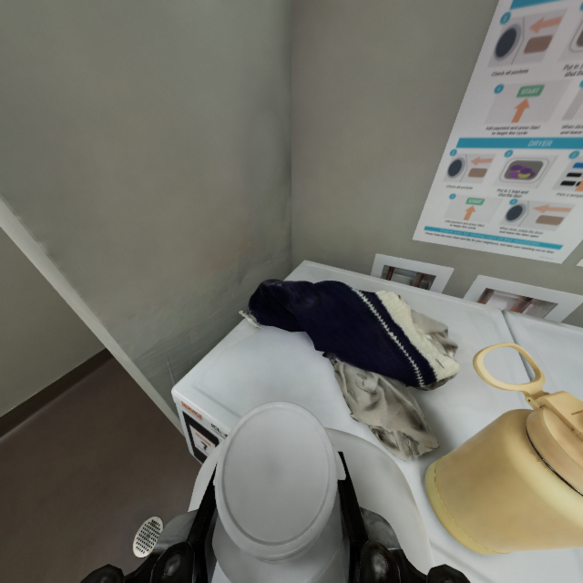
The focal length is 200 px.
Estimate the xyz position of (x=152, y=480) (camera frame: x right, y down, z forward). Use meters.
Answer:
(-0.795, 1.082, 1.162)

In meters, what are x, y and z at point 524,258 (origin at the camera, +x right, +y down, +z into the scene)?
(0.734, -0.105, 0.640)

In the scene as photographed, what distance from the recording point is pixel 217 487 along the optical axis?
2.79 inches

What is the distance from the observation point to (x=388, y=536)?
0.246ft

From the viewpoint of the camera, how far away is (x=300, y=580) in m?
0.07

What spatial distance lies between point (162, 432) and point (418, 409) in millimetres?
1647

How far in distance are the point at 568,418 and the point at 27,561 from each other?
78.86 inches

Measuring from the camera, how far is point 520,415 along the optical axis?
0.657 feet

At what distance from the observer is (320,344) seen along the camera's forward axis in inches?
18.76

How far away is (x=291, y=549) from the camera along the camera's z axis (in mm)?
60

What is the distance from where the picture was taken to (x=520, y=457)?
177 mm

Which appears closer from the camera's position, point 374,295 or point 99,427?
point 374,295

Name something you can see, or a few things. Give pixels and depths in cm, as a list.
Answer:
- dark blue knitted cloth (351, 337): 42.3 cm
- grey beige cloth (384, 399): 37.3 cm
- yellow water bottle (499, 490): 19.3 cm

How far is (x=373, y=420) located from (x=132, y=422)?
1759mm

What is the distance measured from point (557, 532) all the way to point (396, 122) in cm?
84.2

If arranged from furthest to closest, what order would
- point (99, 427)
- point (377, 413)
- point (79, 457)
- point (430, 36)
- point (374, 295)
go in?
point (99, 427), point (79, 457), point (430, 36), point (374, 295), point (377, 413)

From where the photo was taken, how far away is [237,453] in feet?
0.26

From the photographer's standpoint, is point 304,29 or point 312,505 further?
point 304,29
